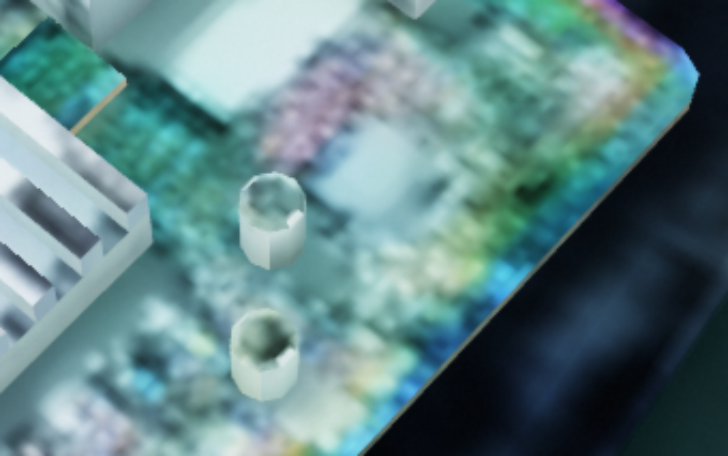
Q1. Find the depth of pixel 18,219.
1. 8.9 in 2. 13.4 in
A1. 1

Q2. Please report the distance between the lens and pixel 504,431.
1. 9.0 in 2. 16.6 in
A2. 1

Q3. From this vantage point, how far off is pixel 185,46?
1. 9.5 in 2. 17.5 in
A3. 1

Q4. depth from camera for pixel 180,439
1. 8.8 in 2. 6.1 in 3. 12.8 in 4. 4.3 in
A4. 1

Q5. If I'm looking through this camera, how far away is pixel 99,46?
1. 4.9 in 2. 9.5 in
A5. 2

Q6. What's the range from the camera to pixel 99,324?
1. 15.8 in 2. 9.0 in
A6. 2

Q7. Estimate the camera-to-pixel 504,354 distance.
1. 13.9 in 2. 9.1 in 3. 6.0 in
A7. 2

